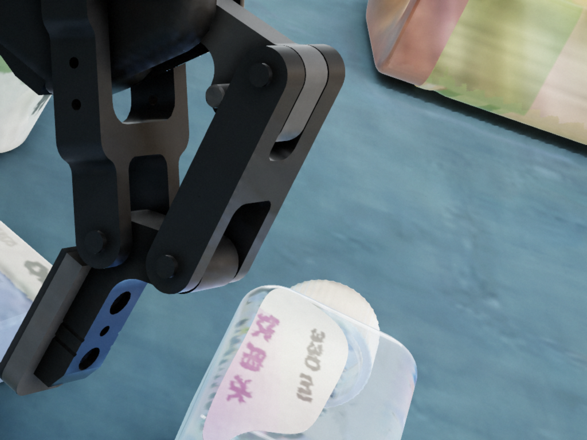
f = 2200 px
need distance point column 157, row 24 to point column 208, row 190
[cm] Tell me briefly.
Estimated: 3.7 cm.

Let me know the depth of point column 423, row 391. [cm] Tell me briefly.
61.4 cm from the camera.

What's the distance to point column 319, row 103 from the camera position in cm? Answer in a sentence.
The depth is 46.9 cm.

Depth estimate for point column 454, row 113, please. [cm] Answer in a sentence.
Point column 454, row 113 sits about 76.8 cm away.

Between point column 359, row 103 and point column 157, row 24, which is further from where the shot was taken? Answer in a sentence.
The more distant is point column 359, row 103.

Estimate the camera's range to point column 6, row 342. [cm] Answer in a sentence.
I'd estimate 52.8 cm.

Need depth of point column 208, row 190 from the camera. [cm] Answer in a sentence.
Point column 208, row 190 sits about 46.4 cm away.

how far is point column 359, row 103 from point column 319, row 103 in real life
[cm] Tell me briefly.
27.6 cm

